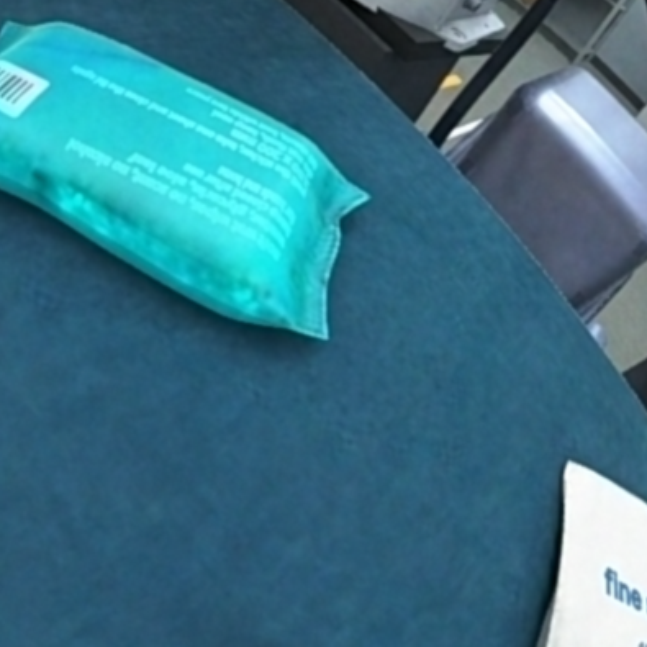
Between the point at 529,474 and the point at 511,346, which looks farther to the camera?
the point at 511,346

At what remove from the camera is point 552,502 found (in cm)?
23.8

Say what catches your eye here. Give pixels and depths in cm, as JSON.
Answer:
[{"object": "teal wet wipes pack", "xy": [166, 210], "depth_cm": 17.5}, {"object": "white food bag", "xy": [616, 579], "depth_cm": 21.1}]

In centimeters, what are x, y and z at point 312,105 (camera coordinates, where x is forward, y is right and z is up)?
(29.8, -0.5, 13.4)

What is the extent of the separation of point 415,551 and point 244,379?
0.100 m

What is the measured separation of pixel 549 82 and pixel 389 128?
0.227 meters

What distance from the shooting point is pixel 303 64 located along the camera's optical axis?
317 millimetres

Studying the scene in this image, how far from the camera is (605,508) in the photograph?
0.791 feet

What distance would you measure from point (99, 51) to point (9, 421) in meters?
0.163

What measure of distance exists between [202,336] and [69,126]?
0.098m

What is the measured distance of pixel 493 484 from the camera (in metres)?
0.229

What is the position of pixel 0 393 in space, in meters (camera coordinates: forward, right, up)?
(0.156, -0.111, -0.030)

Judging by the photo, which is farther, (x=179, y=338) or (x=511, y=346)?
(x=511, y=346)

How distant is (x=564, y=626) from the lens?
18.9 centimetres

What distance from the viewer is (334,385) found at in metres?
0.218

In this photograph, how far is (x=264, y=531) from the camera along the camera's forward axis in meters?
0.178

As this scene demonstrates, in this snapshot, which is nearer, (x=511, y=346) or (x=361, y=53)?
(x=511, y=346)

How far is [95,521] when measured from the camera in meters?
0.154
